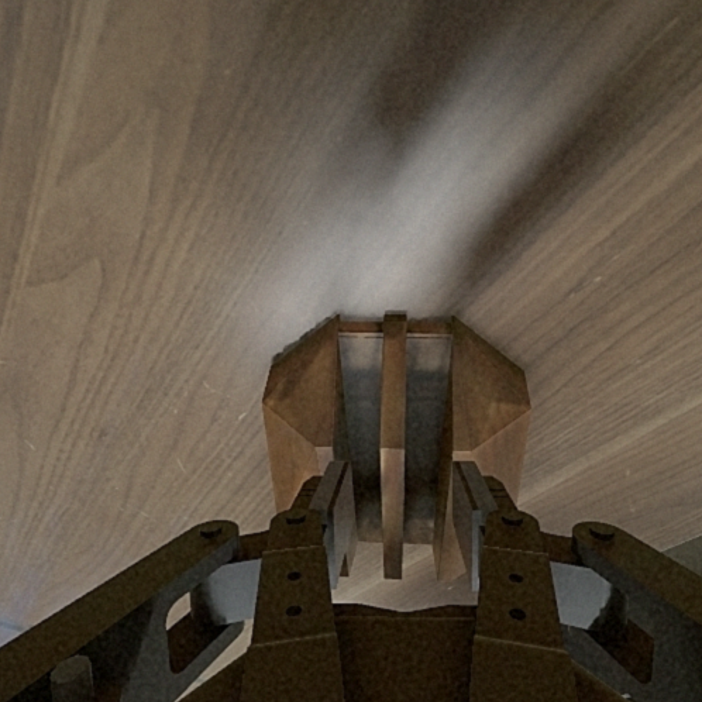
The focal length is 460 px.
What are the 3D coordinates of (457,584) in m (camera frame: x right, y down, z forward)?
(0.081, 0.176, 0.346)

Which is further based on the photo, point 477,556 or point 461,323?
point 461,323

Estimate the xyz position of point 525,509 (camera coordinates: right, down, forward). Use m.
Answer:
(0.108, 0.098, 0.279)

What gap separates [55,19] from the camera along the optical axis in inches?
5.78

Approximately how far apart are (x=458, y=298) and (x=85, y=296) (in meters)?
0.164

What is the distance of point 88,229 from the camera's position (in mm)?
191

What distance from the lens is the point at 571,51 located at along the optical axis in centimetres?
13.5

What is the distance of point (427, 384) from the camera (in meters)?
0.211

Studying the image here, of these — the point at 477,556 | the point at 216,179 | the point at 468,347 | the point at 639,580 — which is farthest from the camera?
the point at 468,347

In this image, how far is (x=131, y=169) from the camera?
0.569 ft

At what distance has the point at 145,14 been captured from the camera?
0.470 ft

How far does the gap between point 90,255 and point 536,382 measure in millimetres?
204

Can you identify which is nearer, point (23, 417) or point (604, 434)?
point (604, 434)

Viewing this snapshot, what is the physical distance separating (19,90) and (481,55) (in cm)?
15.2

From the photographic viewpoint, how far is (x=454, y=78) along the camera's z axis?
0.470 feet

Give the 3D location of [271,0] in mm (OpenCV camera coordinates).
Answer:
(-23, -102, 137)

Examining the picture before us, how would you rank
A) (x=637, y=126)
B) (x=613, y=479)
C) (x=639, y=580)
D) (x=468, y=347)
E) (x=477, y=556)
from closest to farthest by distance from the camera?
1. (x=639, y=580)
2. (x=477, y=556)
3. (x=637, y=126)
4. (x=468, y=347)
5. (x=613, y=479)

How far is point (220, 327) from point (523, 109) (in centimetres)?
15.0

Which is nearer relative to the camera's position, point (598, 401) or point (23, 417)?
point (598, 401)

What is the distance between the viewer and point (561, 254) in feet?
0.574

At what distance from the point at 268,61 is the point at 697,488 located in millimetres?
298

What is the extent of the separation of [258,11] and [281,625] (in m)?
0.158

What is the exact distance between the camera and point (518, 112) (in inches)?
5.78
